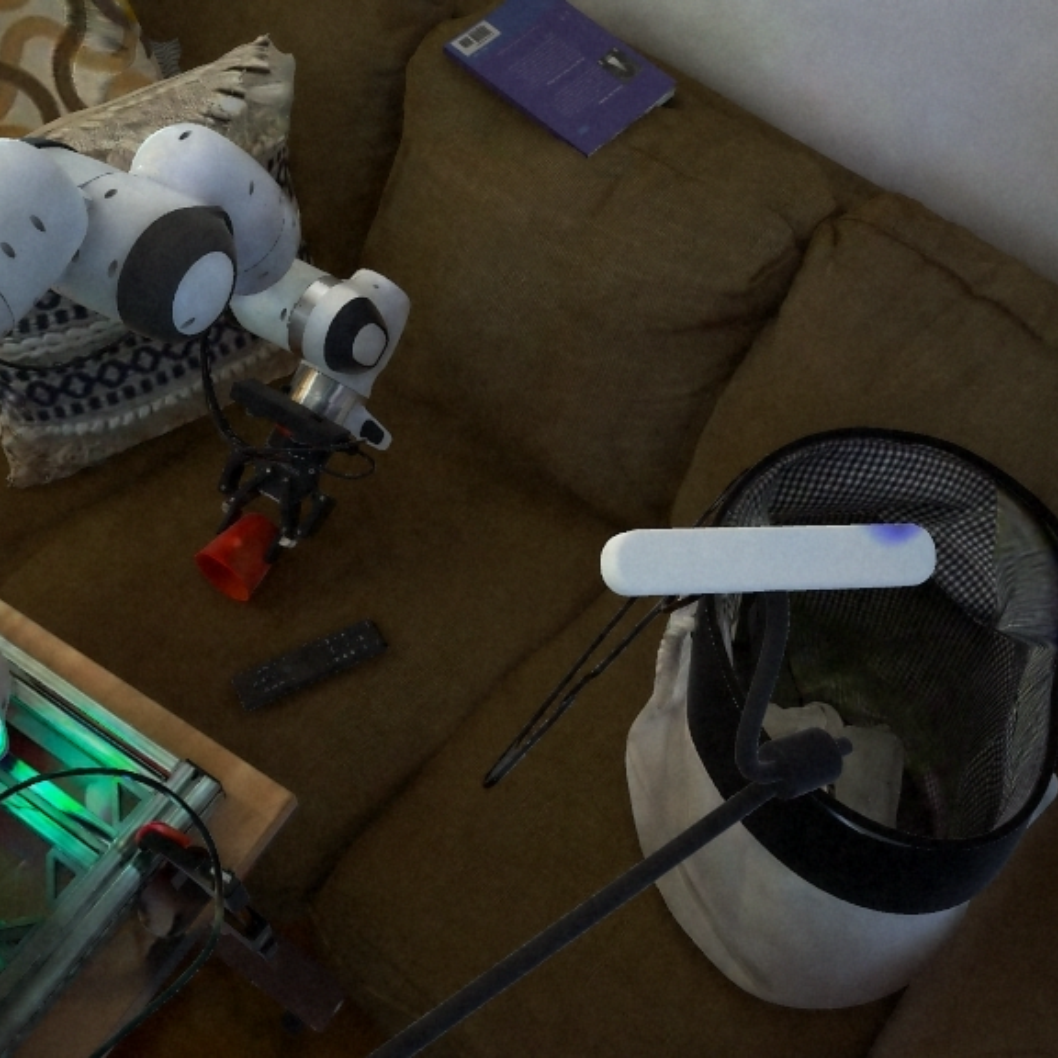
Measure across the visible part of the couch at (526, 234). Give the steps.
Real span ≈ 47.8 cm
Edge pixels: (395, 160), (736, 353)
Span in the image = √((736 − 395)² + (353 − 160)²) = 392 px
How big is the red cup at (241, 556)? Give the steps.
Real span ≈ 10.6 cm
Edge pixels: (214, 584), (275, 523)
Span in the image = √((275 − 214)² + (584 − 523)²) = 86 px
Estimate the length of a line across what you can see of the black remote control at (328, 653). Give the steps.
Real span ≈ 17.4 cm
Edge pixels: (239, 694), (380, 631)
Span in the image = √((380 − 239)² + (694 − 631)²) = 154 px
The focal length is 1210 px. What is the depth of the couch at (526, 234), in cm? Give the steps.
Distance from the camera = focal length × real span ÷ span in the image = 1210 × 47.8 ÷ 392 = 147.5 cm
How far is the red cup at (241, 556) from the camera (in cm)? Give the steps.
Distance from the camera = focal length × real span ÷ span in the image = 1210 × 10.6 ÷ 86 = 149.1 cm
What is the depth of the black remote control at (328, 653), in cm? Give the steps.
Distance from the camera = focal length × real span ÷ span in the image = 1210 × 17.4 ÷ 154 = 136.7 cm
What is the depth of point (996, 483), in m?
1.07
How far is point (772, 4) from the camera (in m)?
1.37
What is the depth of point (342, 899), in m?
1.26
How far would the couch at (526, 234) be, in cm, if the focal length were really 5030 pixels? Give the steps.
Distance from the camera = focal length × real span ÷ span in the image = 5030 × 47.8 ÷ 392 = 613.4 cm
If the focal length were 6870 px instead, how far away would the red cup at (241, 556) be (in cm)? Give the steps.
Distance from the camera = focal length × real span ÷ span in the image = 6870 × 10.6 ÷ 86 = 846.8 cm
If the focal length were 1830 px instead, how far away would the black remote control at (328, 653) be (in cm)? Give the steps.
Distance from the camera = focal length × real span ÷ span in the image = 1830 × 17.4 ÷ 154 = 206.8 cm
